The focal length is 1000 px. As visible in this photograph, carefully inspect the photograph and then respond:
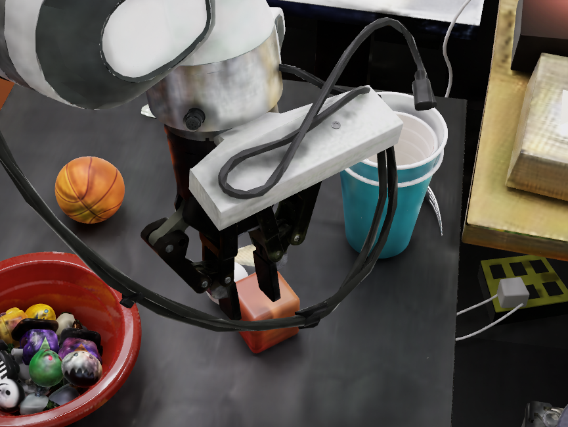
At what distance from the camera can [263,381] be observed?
0.84 m

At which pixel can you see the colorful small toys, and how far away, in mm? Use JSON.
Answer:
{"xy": [39, 347], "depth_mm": 818}

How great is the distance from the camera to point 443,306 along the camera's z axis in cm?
90.1

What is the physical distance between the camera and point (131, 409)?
82.4cm

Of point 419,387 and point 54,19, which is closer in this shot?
point 54,19

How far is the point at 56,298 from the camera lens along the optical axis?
0.87 meters

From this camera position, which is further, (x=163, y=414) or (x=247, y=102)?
(x=163, y=414)

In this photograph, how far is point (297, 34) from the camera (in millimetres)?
2356

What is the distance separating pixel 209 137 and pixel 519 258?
1.31 m

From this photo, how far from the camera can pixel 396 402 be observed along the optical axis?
0.83 meters

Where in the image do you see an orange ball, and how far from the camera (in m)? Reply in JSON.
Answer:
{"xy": [98, 200], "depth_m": 0.925}

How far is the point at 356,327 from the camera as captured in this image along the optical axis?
2.897 feet

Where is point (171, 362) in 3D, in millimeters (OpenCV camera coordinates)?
(-96, 126, 856)

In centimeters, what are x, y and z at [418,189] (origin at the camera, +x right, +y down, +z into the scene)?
(11.6, -2.0, 86.3)

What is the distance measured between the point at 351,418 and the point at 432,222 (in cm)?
23.4

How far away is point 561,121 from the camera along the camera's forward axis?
96.5cm

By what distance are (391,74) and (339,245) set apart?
4.489 ft

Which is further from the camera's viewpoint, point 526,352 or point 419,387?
point 526,352

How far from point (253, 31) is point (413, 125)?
0.33 m
